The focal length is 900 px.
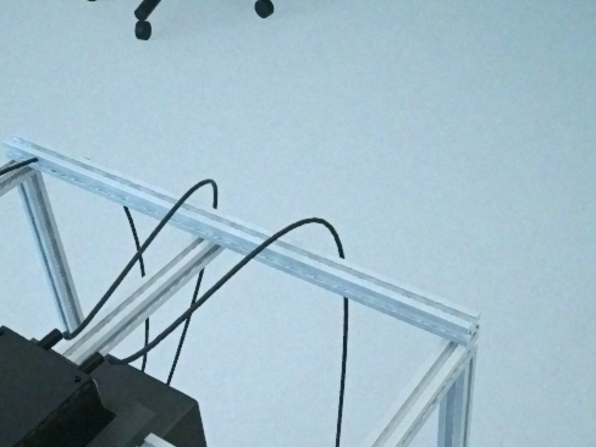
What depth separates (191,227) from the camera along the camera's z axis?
2.529 ft

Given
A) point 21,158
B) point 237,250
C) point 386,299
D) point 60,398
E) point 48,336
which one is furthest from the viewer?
point 21,158

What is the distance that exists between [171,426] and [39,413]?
36.3 cm

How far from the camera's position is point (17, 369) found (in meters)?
0.565

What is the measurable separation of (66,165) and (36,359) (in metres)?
0.304

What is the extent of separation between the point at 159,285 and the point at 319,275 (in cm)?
13.0

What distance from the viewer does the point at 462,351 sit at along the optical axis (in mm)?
647

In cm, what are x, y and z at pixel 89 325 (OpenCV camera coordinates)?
(-16.1, 7.9, 69.3)

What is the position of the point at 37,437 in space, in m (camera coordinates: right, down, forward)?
(-0.154, 0.127, 0.529)

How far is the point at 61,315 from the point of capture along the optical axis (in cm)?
101.8

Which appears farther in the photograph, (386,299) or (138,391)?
(138,391)

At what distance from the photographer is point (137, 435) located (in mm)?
569

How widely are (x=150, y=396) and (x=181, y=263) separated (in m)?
0.232

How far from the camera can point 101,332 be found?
2.251ft

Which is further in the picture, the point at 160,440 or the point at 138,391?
the point at 138,391

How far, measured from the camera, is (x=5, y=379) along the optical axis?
559mm

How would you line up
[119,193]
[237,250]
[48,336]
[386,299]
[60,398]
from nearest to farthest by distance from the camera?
[60,398] < [48,336] < [386,299] < [237,250] < [119,193]

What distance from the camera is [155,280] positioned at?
29.10 inches

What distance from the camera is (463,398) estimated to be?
68.4cm

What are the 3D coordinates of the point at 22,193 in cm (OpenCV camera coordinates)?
(-27.9, -3.0, 91.2)

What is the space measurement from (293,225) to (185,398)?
303 millimetres

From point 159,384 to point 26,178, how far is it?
24.9 cm

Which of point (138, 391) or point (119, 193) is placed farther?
point (138, 391)
